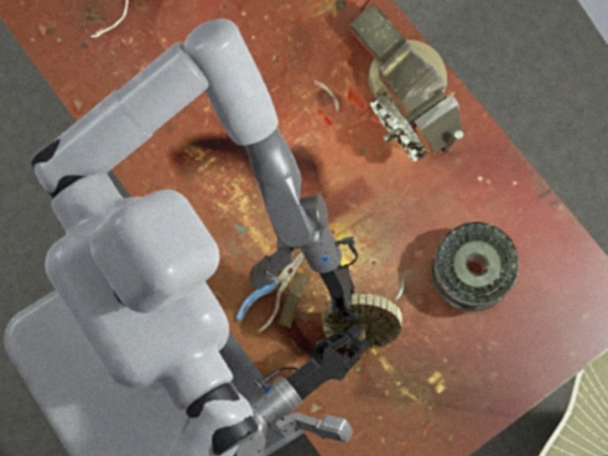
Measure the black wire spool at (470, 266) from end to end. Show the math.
True size: about 14.4 cm
Opposite edges: (432, 266), (518, 266)
Size in pixels = 518 - 432 = 86 px
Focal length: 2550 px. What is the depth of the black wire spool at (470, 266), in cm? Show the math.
Depth = focal length * true size / size in pixels = 2550 * 14.4 / 86 = 427.0 cm
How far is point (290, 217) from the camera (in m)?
3.97
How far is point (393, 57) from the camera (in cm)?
430.3
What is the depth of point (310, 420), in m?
4.16
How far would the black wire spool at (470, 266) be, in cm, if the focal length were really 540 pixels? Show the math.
Depth = focal length * true size / size in pixels = 540 * 14.4 / 86 = 90.4 cm
